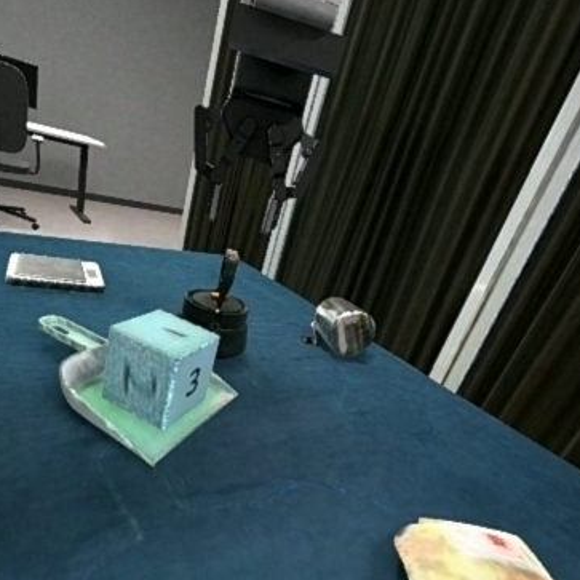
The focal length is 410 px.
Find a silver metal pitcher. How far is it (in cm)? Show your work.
Position in the image: (349, 329)
Endpoints: (314, 316), (370, 344)
Span in pixels = sqrt((370 - 314)**2 + (344 - 316)**2) = 63 px
True span ~ 9.5 cm
Depth = focal length * true span / span in pixels = 410 * 9.5 / 63 = 61.8 cm
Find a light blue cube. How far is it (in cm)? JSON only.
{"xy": [138, 371], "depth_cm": 33.0}
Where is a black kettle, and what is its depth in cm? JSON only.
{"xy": [229, 349], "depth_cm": 46.9}
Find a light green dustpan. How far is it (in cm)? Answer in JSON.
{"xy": [74, 374], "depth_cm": 36.0}
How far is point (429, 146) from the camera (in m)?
0.769
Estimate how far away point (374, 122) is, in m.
0.845
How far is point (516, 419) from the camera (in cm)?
71.2
